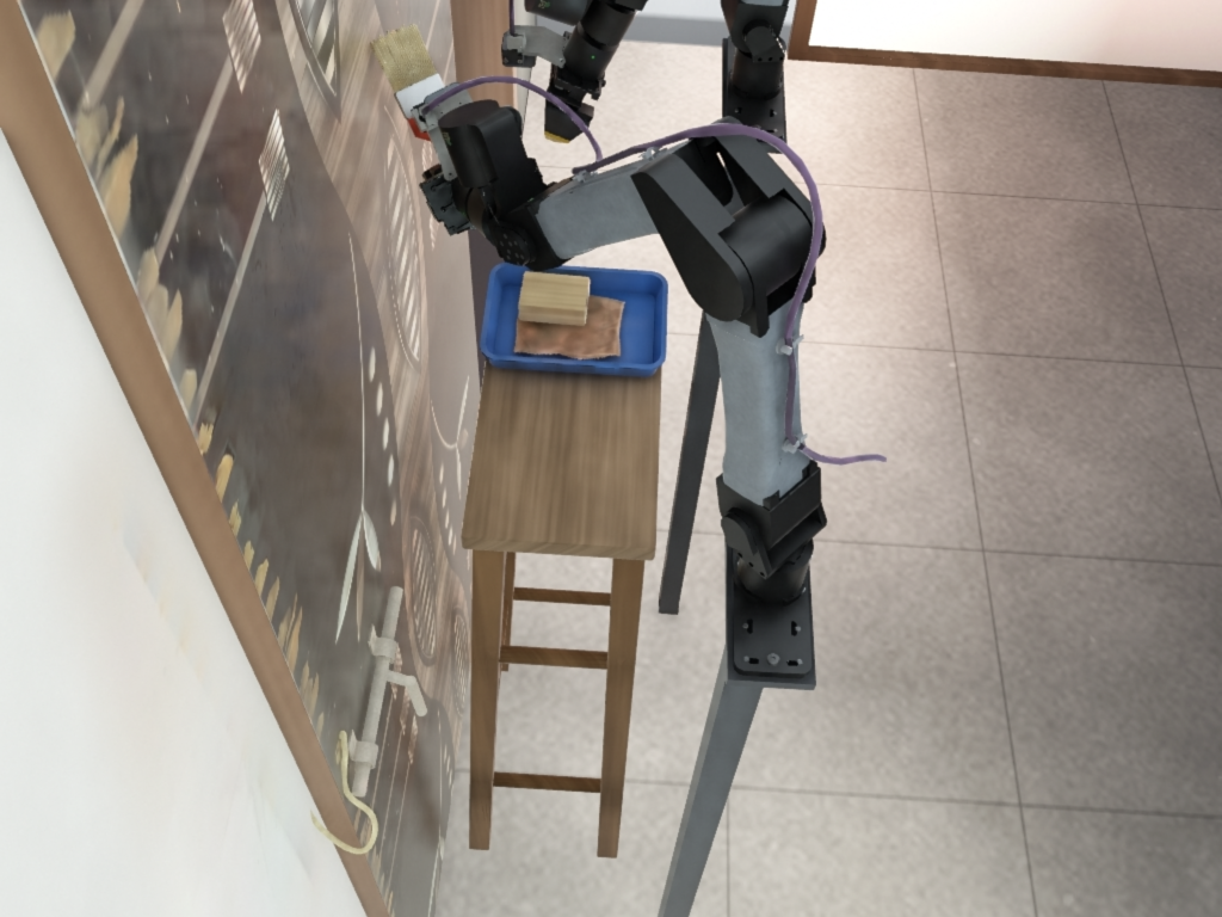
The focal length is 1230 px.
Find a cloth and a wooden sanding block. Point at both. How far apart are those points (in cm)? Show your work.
Cloth: pixel (597, 336), depth ≈ 161.2 cm
Wooden sanding block: pixel (556, 294), depth ≈ 160.6 cm
Gap across the image ≈ 7.6 cm
Depth gap = 161.2 - 160.6 = 0.6 cm
Distance = √(gap across the image² + depth gap²) = √(7.6² + 0.6²) = 7.6 cm
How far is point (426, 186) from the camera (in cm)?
118.4
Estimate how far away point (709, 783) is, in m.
1.54
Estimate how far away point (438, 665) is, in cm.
209.5
